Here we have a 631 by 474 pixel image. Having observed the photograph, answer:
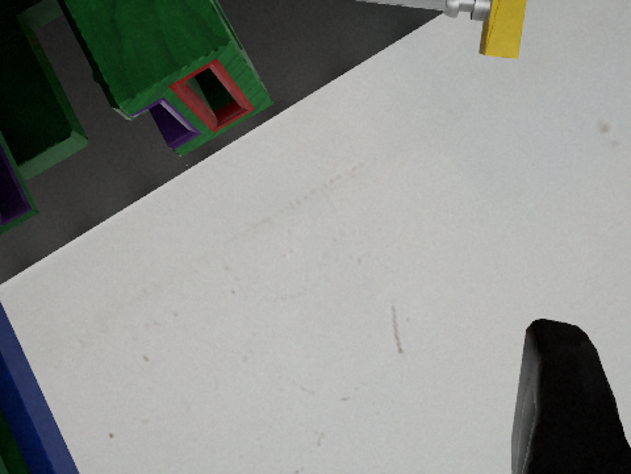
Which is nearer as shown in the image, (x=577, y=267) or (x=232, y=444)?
(x=577, y=267)

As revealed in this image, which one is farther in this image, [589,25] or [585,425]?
[589,25]

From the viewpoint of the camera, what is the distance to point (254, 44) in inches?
16.84

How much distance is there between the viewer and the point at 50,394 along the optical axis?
555 millimetres

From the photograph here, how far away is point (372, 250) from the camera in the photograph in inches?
20.04

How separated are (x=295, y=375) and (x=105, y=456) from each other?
0.122 metres

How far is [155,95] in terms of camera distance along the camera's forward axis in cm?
17.0

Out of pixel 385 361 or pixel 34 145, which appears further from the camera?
pixel 385 361

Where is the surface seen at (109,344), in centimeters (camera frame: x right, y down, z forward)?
(-11.8, 6.1, 54.7)

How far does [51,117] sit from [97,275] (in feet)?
1.115

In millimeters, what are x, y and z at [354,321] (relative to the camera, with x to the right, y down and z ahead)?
(21, 45, 509)

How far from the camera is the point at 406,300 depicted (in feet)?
1.646

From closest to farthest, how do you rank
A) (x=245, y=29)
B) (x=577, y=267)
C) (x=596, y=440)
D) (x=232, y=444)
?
(x=596, y=440) < (x=245, y=29) < (x=577, y=267) < (x=232, y=444)

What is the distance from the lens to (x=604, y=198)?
1.569 ft

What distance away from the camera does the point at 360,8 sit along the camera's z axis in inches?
17.61

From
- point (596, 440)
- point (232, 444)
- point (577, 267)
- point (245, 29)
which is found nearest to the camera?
point (596, 440)

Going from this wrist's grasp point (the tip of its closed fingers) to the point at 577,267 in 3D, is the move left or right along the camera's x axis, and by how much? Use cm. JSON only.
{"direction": "right", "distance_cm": 8.2}

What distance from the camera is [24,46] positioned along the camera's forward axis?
227 millimetres

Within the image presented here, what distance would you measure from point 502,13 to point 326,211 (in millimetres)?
170

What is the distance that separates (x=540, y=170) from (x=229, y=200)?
171 mm

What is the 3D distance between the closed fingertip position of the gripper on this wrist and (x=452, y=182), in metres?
0.383

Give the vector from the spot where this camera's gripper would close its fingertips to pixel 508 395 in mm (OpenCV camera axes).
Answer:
(47, 62, 363)

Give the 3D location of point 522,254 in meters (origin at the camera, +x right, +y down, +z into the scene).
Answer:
(0.106, 0.009, 0.487)

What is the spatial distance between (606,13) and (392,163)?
5.25 inches

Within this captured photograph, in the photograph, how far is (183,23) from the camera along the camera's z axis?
0.167 metres

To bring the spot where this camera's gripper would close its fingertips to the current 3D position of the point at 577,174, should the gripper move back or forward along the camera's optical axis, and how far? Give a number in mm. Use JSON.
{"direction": "forward", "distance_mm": 362}

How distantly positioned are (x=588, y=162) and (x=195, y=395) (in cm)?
24.5
